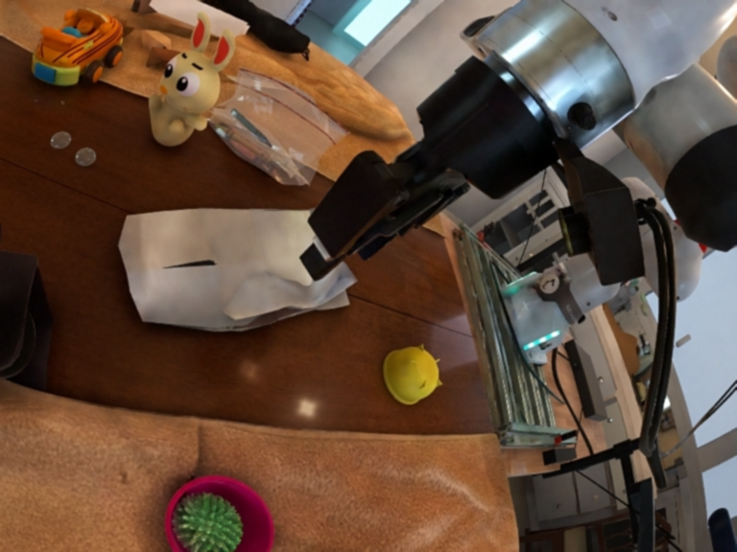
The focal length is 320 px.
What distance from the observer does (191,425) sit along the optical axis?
0.509 feet

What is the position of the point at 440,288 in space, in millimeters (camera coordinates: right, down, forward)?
(109, 20, 475)

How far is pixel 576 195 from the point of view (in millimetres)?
136

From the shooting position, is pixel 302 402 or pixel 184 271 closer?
pixel 184 271

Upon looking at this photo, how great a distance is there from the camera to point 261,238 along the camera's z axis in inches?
9.99

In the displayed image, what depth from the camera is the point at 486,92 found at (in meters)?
0.129

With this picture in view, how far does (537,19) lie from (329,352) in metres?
0.280

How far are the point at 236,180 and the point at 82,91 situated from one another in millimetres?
214

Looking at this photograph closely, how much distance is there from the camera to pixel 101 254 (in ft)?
0.567

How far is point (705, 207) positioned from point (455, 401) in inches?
13.03

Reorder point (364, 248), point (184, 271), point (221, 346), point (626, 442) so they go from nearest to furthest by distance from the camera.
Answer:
point (184, 271), point (221, 346), point (364, 248), point (626, 442)

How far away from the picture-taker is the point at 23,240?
128 mm

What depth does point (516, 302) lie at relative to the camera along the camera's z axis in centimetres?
56.6

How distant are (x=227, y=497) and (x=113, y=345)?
0.388ft

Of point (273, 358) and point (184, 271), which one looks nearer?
point (184, 271)

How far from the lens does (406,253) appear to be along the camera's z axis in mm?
457

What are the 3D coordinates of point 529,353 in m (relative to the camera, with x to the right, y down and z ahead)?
(0.319, 0.153, 0.571)
